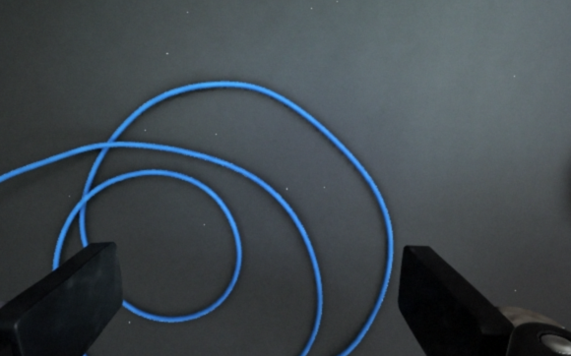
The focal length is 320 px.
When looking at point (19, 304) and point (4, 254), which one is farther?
point (4, 254)

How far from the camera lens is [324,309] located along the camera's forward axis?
0.405 metres

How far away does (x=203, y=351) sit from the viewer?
1.386 feet

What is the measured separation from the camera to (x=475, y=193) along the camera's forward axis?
37.7cm

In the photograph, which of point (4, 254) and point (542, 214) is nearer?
point (542, 214)

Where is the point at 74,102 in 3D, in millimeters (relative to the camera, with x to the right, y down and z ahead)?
(-263, -94, 391)

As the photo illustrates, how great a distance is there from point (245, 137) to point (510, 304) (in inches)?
14.88

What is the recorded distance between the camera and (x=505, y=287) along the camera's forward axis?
389 millimetres

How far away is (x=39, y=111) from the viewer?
0.395m

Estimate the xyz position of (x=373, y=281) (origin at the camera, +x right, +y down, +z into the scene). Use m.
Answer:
(0.109, 0.129, 0.397)

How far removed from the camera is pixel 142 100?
15.20 inches

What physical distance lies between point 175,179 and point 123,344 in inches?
9.63

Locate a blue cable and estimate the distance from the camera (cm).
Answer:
(85,197), 39.3 cm

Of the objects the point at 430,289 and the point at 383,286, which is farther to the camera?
the point at 383,286

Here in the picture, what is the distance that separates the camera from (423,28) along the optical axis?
0.359 metres

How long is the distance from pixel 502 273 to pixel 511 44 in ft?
0.858

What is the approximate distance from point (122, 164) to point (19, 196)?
152 millimetres

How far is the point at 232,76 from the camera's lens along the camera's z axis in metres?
0.377
